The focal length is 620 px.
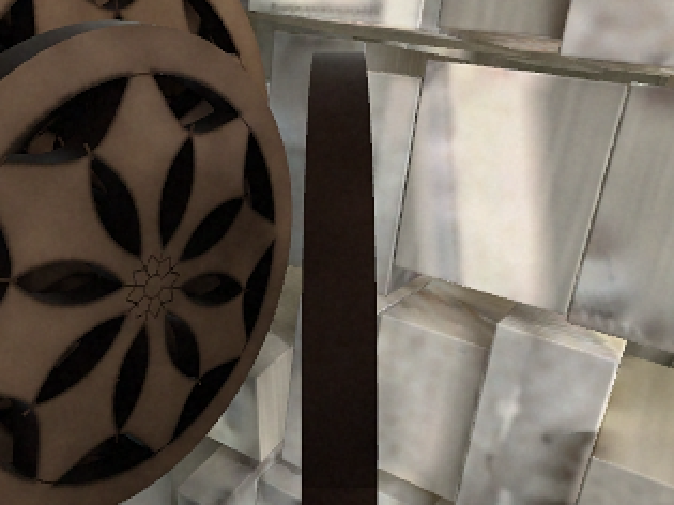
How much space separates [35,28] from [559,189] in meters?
0.161

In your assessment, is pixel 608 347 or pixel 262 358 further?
pixel 262 358

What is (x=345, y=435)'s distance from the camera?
74 millimetres

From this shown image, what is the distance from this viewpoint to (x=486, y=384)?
8.91 inches

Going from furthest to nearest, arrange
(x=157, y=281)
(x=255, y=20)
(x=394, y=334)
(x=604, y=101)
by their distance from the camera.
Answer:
(x=255, y=20)
(x=394, y=334)
(x=604, y=101)
(x=157, y=281)

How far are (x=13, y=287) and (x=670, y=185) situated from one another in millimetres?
184

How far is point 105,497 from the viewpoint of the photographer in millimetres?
176

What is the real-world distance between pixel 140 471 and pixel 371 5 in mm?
166

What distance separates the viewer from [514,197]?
21.7cm

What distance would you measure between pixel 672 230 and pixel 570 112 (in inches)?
1.93

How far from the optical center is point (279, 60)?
0.254 meters

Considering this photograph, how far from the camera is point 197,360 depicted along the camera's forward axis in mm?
199

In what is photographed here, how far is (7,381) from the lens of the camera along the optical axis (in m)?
0.139

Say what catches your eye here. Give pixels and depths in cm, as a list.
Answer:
- brown carved wooden disc (349, 270): 7.9 cm

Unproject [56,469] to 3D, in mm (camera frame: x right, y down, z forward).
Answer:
(-72, 56, 158)

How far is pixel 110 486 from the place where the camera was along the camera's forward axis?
6.96 inches

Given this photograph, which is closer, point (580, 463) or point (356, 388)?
point (356, 388)

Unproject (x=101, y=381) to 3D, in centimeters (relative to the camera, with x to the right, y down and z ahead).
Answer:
(-6.3, 3.5, 16.4)
